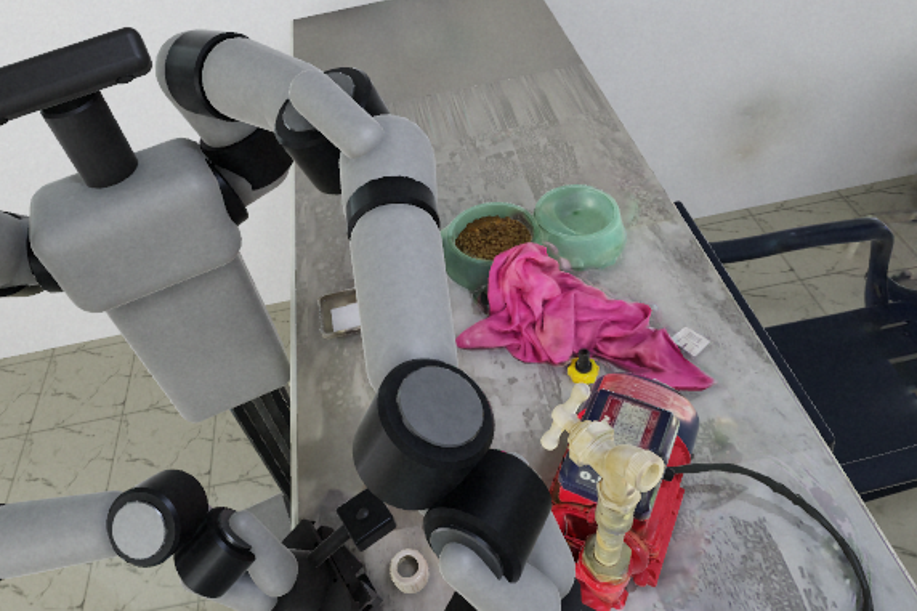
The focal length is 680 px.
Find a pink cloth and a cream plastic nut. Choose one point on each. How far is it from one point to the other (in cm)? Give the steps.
Pink cloth: pixel (518, 291), depth ≈ 93.5 cm
Cream plastic nut: pixel (420, 578), depth ≈ 69.5 cm
Offset in the image plane ≈ 31.6 cm
Depth offset = 93.5 - 69.5 = 24.0 cm
Straight-line distance = √(offset in the image plane² + depth offset²) = √(31.6² + 24.0²) = 39.7 cm
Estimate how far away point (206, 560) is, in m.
0.556
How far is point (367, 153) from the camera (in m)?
0.467
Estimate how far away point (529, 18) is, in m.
1.528
